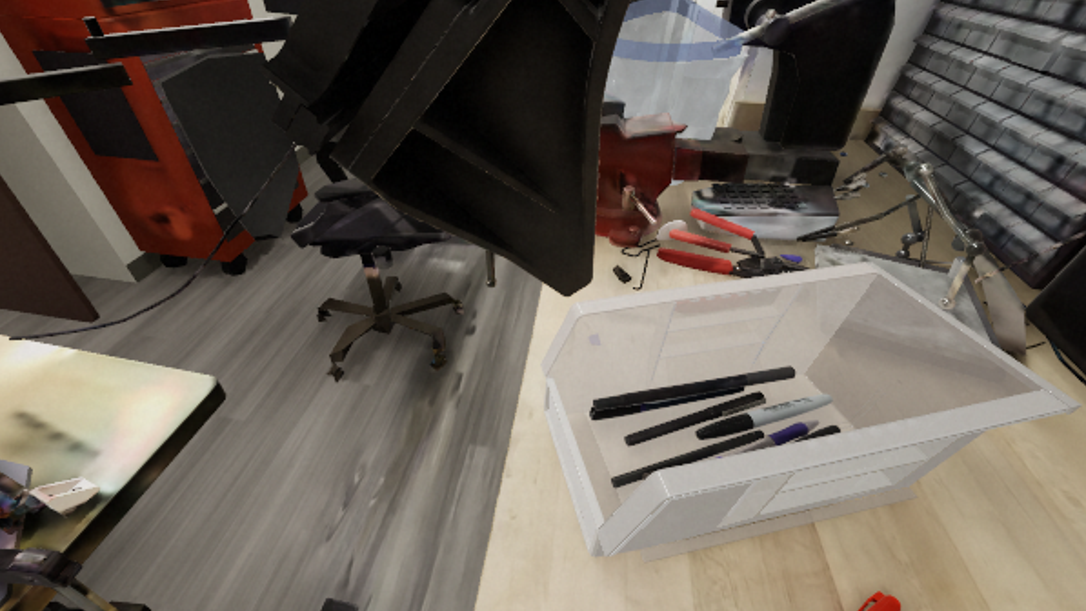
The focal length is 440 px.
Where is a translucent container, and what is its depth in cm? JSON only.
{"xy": [892, 413], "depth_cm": 34.2}
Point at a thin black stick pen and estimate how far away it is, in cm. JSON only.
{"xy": [619, 480], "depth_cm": 32.6}
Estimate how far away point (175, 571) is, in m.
1.111
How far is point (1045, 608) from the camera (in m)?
0.276
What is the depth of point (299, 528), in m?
1.195
